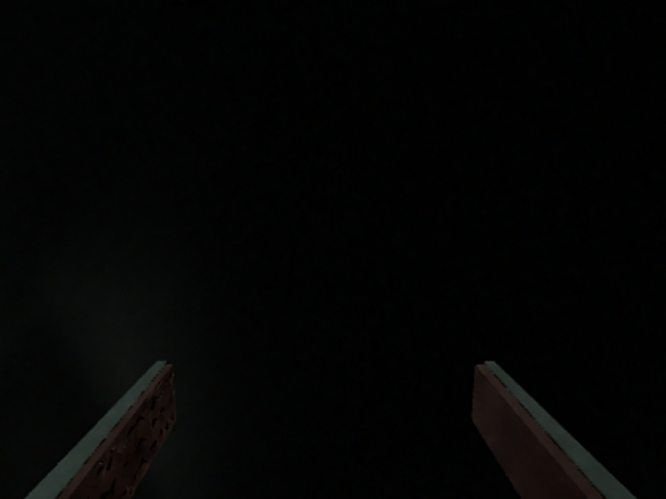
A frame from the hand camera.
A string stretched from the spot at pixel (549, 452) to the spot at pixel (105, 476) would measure 0.10 m.
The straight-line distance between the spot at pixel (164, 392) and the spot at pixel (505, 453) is 0.10 m.
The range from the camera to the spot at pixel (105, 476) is 0.08 m.
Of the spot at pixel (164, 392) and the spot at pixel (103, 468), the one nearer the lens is the spot at pixel (103, 468).
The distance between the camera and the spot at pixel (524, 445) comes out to 0.09 m.
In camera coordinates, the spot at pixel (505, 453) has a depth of 0.10 m.
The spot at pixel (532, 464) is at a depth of 0.09 m.
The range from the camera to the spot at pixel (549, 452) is 0.08 m.
